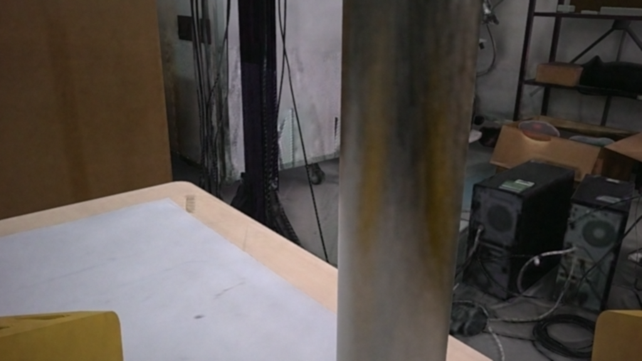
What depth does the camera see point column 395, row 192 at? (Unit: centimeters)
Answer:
Maybe 7.1 centimeters.
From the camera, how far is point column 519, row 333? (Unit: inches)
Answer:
Looks like 58.3 inches.
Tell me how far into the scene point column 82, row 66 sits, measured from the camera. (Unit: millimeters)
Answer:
Roughly 1831 millimeters from the viewpoint.
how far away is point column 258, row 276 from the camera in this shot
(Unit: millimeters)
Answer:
Maybe 511 millimeters.
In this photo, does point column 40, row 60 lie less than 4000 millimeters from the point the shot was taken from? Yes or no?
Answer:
yes
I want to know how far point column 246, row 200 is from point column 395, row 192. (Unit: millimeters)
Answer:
They're about 1545 millimeters apart.
